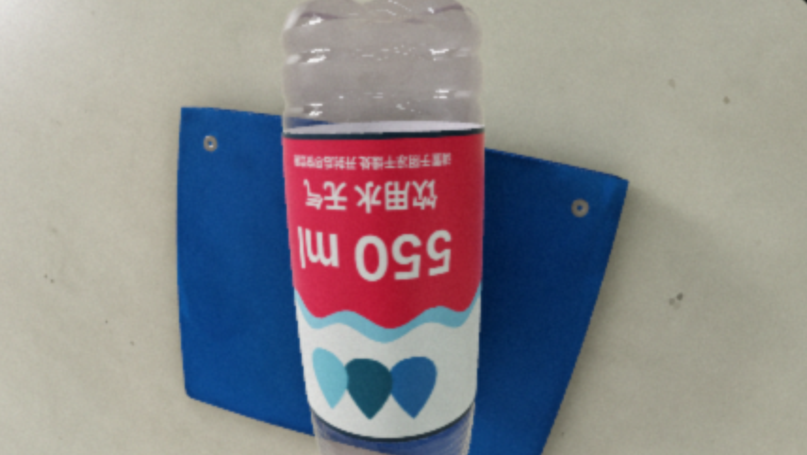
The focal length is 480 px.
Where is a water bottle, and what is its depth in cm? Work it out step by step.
Position in the image: (415, 335)
Edges: (292, 270), (482, 266)
Size in the image = sqrt((482 - 292)^2 + (270 - 266)^2) = 190 px
Actual size ≈ 5.7 cm
Depth = focal length * actual size / size in the image = 480 * 5.7 / 190 = 14.4 cm
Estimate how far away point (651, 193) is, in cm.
19.0
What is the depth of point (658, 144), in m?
0.185
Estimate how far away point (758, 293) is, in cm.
19.3
